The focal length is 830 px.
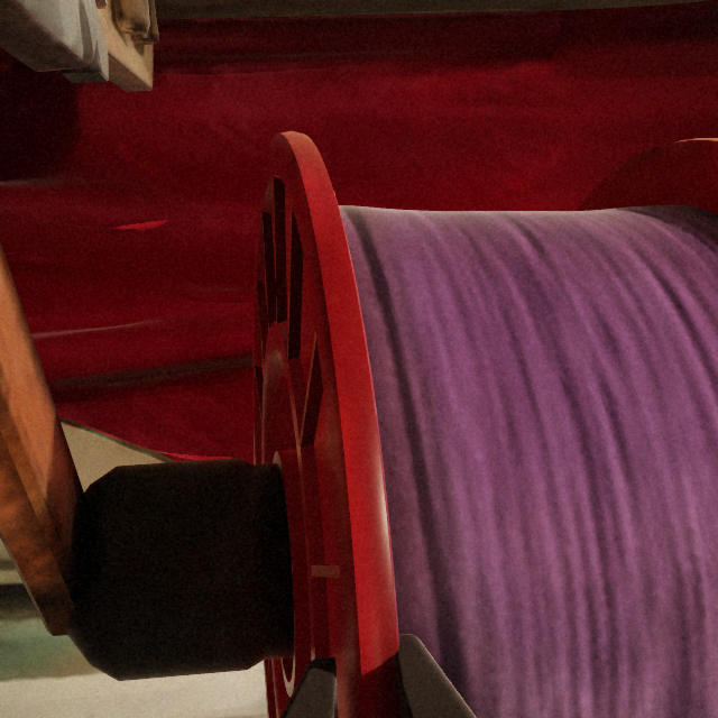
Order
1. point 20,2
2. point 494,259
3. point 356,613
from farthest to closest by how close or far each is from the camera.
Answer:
point 20,2, point 494,259, point 356,613

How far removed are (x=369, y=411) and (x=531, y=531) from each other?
0.033 meters

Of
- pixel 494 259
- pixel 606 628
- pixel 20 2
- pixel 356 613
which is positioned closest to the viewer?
pixel 356 613

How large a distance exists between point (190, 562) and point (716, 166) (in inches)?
5.53

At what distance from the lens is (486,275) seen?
14.8 cm

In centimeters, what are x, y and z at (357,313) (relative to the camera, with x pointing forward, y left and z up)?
(11.4, 0.0, 0.6)

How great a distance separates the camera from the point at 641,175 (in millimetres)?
210

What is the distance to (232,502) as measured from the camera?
17.7cm

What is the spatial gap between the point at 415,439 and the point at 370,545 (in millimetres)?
25

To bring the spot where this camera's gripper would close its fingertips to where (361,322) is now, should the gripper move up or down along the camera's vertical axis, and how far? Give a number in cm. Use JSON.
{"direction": "up", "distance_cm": 4.8}

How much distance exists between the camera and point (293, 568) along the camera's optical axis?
0.167 metres

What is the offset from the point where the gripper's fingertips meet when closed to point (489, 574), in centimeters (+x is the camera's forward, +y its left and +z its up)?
(0.8, -1.8, 1.2)

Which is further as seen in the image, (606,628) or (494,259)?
(494,259)

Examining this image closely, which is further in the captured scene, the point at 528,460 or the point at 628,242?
the point at 628,242

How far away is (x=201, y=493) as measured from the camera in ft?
0.583

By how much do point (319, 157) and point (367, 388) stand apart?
0.174ft

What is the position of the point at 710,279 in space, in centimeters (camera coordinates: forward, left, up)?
(15.3, -6.5, 1.5)

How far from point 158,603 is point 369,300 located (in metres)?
0.079

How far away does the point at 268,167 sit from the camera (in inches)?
7.47

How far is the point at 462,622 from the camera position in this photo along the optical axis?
0.376 feet

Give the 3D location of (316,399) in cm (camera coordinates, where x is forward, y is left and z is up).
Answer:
(13.5, 0.7, -0.7)

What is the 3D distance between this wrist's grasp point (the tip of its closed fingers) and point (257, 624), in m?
0.069

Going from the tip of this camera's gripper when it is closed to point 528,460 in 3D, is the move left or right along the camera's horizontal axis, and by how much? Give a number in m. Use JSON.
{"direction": "right", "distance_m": 0.025}

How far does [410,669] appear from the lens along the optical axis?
93 millimetres

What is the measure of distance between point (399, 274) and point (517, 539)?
0.164ft

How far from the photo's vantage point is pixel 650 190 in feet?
0.676
